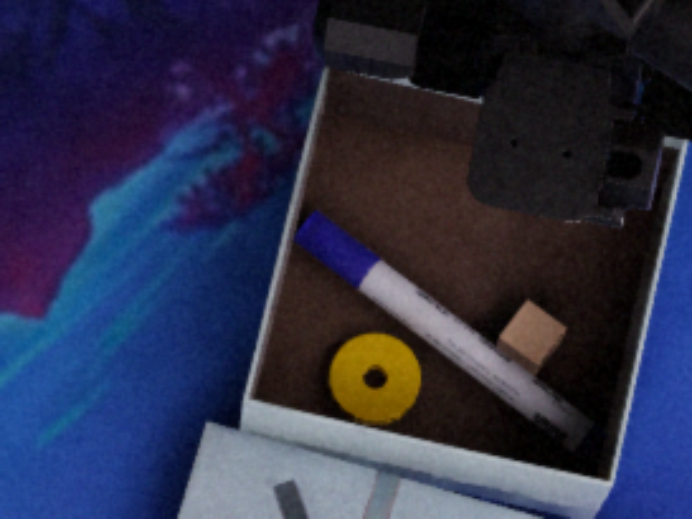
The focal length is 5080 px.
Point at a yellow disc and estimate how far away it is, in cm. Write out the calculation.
Pixel: (406, 363)
Edges: (329, 378), (420, 378)
Size in pixels = 420 - 329 = 91 px
Physical size: about 3.6 cm
Depth = focal length * physical size / size in pixels = 5080 * 3.6 / 91 = 201.0 cm
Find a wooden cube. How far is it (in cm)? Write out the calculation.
Pixel: (538, 330)
Edges: (509, 321), (552, 353)
Size in pixels = sqrt((552 - 509)^2 + (353 - 321)^2) = 54 px
Physical size: about 2.1 cm
Depth = focal length * physical size / size in pixels = 5080 * 2.1 / 54 = 197.6 cm
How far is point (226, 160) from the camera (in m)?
2.035
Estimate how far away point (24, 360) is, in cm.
200.2
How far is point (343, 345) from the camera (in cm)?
200.8
